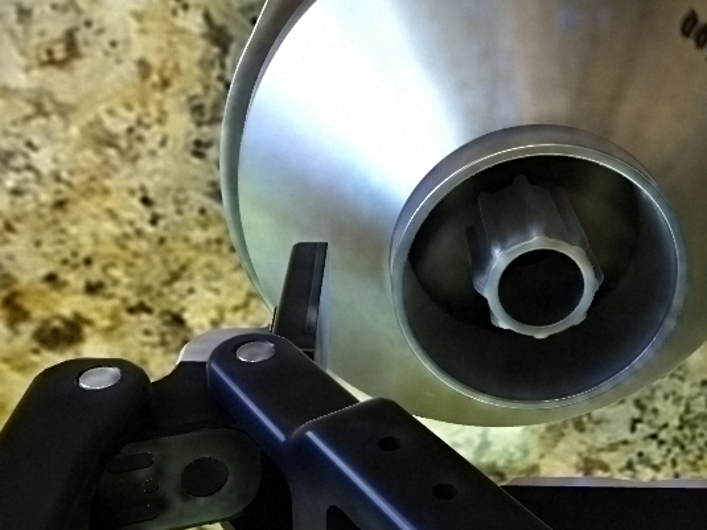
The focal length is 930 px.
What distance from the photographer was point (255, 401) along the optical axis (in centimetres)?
10.8

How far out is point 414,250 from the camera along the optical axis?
7.82 inches

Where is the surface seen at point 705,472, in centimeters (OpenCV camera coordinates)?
(11.3, 6.6, 29.2)

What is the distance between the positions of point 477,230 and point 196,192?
9.8cm

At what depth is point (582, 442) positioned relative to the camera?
0.29 m

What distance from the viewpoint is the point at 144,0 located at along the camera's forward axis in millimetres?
236

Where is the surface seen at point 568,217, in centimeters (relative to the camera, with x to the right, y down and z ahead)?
(4.2, -0.9, 17.6)

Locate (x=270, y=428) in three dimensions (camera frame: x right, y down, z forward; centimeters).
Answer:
(-0.9, 1.8, 10.4)

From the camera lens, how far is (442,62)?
178 mm

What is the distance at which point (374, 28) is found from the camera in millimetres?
186

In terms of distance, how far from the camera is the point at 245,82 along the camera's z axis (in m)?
0.21

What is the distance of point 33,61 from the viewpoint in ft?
0.80

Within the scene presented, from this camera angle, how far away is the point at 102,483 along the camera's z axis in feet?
0.37
